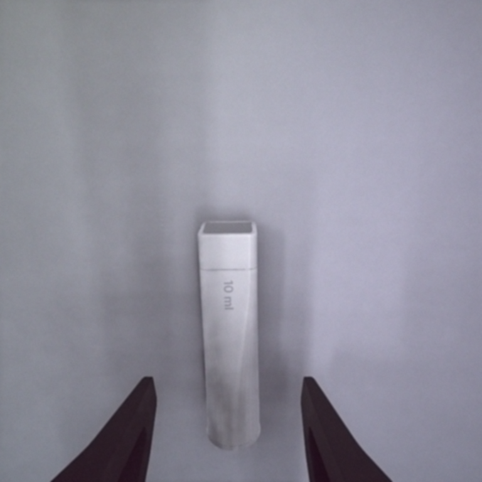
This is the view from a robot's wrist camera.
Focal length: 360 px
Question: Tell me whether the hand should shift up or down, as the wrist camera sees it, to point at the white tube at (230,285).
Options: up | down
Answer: up

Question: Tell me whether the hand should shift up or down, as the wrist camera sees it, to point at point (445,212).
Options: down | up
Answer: up

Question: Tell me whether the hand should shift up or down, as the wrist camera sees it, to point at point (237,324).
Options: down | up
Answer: up

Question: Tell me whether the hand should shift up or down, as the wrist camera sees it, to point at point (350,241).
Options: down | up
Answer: up

